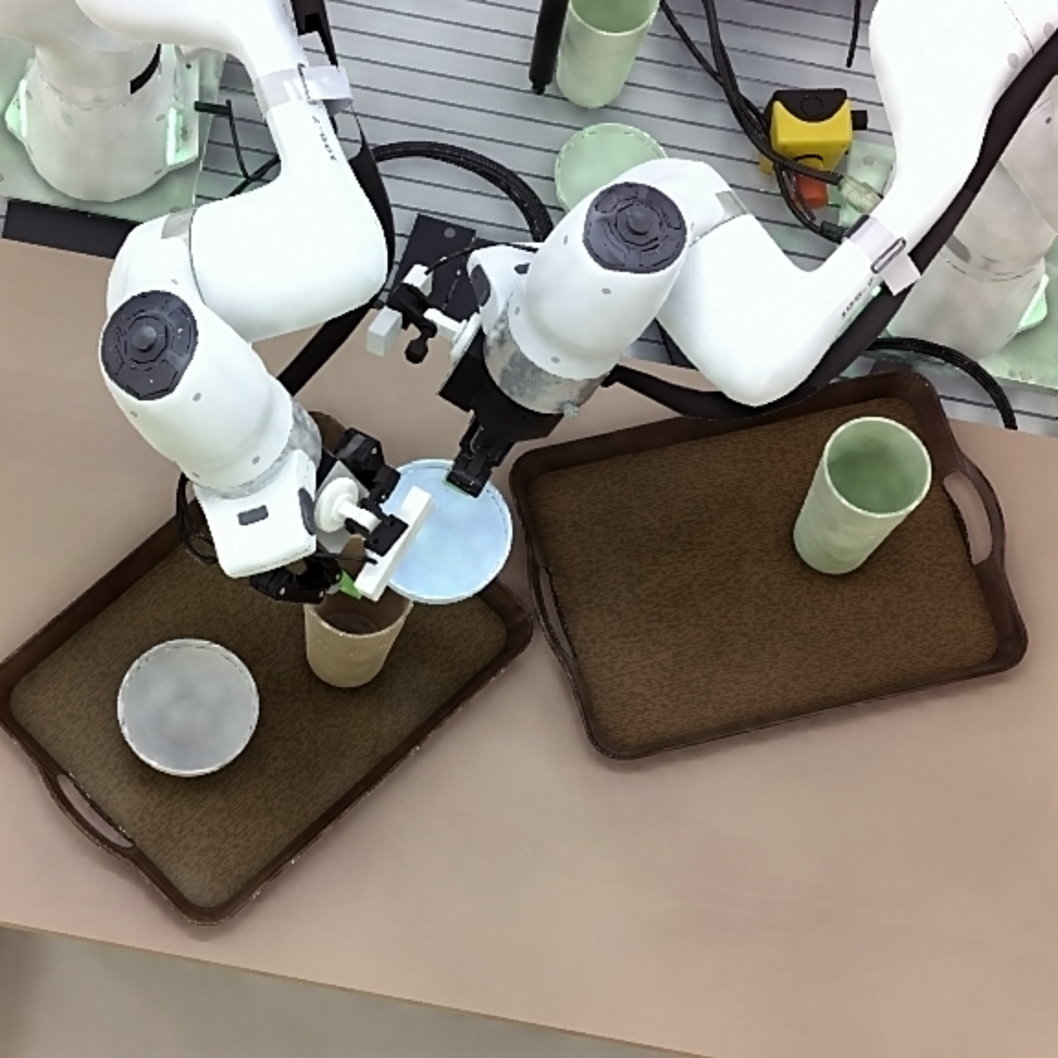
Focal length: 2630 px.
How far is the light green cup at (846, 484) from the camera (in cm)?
223.2
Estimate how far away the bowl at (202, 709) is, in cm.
212.6
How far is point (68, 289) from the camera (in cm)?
231.5
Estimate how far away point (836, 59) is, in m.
2.62
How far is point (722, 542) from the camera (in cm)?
226.0
